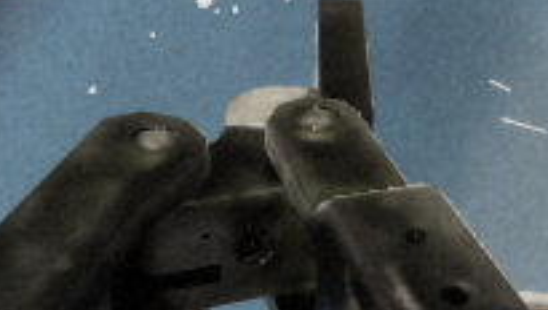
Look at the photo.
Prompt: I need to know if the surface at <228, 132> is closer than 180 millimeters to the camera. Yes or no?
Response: yes

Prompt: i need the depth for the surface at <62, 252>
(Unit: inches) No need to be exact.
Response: roughly 4 inches

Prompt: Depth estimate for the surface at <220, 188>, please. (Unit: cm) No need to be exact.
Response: roughly 12 centimeters

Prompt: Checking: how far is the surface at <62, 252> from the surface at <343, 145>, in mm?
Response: roughly 34 millimeters

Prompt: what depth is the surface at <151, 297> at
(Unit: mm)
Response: roughly 124 millimeters

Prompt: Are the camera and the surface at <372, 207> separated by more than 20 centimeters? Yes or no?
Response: no

